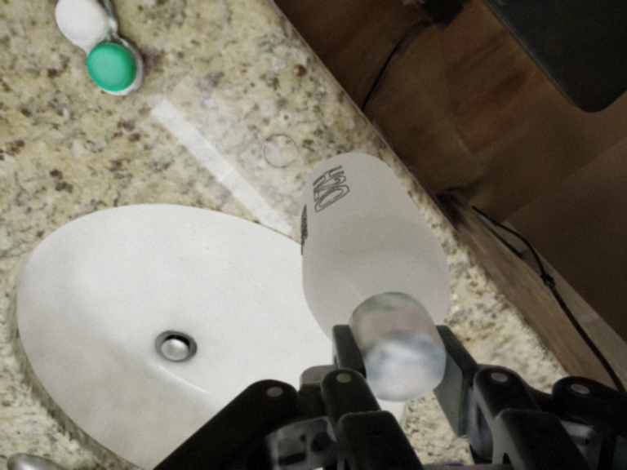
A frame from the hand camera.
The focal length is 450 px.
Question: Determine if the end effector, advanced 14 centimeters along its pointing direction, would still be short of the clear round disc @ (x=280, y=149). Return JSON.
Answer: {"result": true}

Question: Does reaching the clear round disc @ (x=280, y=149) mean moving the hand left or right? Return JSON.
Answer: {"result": "left"}

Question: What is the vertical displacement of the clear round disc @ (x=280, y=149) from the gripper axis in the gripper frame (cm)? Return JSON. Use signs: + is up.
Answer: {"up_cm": 7.1}

